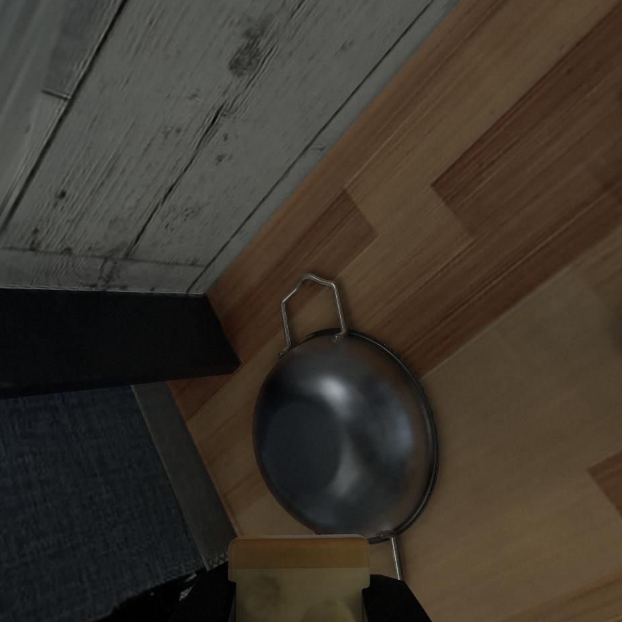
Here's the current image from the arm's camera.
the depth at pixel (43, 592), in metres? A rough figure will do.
around 0.23 metres
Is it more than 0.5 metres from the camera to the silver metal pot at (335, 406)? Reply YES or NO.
NO
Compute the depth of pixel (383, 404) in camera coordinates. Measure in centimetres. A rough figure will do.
around 21 centimetres
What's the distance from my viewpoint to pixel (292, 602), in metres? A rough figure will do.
around 0.14 metres
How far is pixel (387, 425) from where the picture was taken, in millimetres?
around 203 millimetres
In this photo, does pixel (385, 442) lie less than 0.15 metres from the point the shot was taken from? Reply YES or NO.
NO
